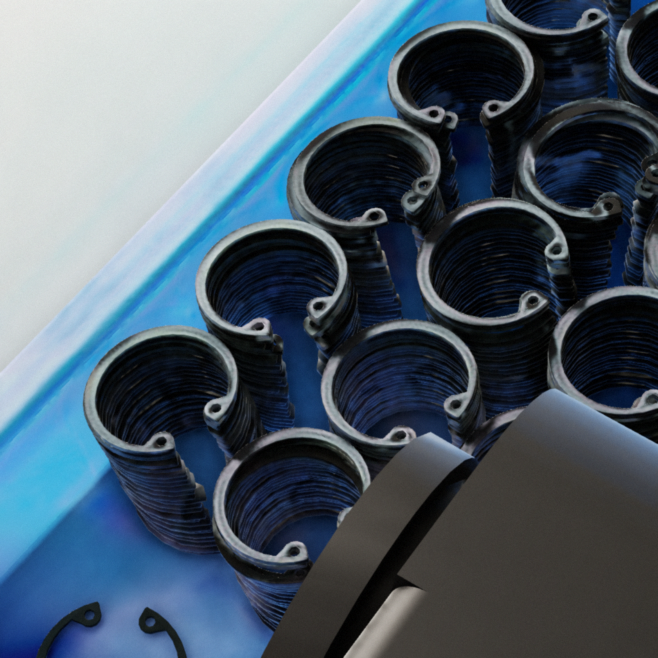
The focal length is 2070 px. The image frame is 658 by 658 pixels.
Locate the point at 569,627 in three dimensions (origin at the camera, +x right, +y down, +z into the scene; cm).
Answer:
(1.9, 2.3, 16.2)

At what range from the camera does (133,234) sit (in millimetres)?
539

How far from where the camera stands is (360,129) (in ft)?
1.69

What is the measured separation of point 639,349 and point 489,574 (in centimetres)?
34.6

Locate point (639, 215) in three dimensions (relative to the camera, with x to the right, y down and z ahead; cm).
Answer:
(7.5, -2.8, 50.3)

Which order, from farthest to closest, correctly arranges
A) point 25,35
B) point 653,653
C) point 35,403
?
point 25,35 → point 35,403 → point 653,653

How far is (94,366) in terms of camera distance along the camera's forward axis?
0.49 m

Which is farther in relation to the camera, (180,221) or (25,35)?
(25,35)

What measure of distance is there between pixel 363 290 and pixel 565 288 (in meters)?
0.05

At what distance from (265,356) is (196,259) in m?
0.03

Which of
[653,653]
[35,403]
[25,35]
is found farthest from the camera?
[25,35]

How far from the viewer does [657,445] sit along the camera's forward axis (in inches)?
7.33

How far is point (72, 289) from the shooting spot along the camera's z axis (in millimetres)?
533

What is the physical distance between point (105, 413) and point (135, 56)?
0.12 metres

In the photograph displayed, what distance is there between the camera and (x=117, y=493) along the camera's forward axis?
1.656ft

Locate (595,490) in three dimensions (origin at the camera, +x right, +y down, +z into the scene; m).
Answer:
(0.022, 0.013, 0.172)

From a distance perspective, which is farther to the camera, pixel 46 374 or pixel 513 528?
pixel 46 374

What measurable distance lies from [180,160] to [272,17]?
0.05m

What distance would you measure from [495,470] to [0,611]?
33.8cm

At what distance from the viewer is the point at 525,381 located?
497 millimetres

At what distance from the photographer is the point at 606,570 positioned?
16.6cm

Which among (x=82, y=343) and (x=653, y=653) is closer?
(x=653, y=653)

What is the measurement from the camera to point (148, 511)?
1.599ft
